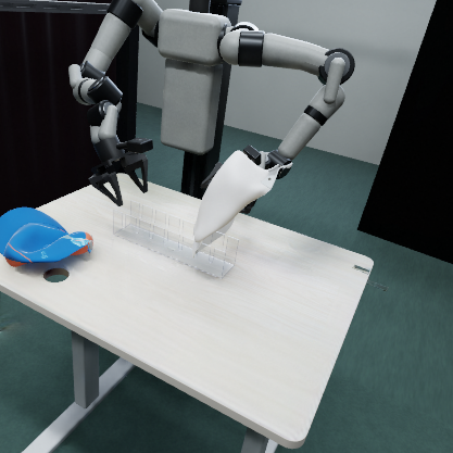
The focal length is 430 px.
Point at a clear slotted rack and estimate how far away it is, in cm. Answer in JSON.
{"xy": [154, 233], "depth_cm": 95.9}
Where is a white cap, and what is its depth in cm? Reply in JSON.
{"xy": [231, 186], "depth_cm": 77.3}
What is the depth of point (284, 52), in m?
1.080
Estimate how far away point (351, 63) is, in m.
1.067
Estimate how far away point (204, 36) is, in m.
1.191
